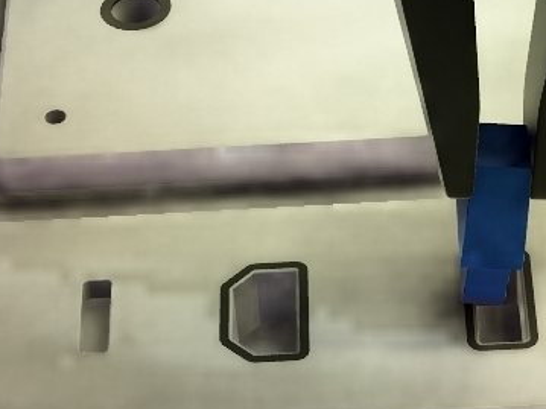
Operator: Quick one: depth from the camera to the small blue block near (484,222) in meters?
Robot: Roughly 0.429 m.
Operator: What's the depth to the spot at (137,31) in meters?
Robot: Roughly 0.507 m.
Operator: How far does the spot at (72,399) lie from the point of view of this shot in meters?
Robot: Roughly 0.439 m.
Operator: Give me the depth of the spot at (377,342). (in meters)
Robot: Roughly 0.444 m.
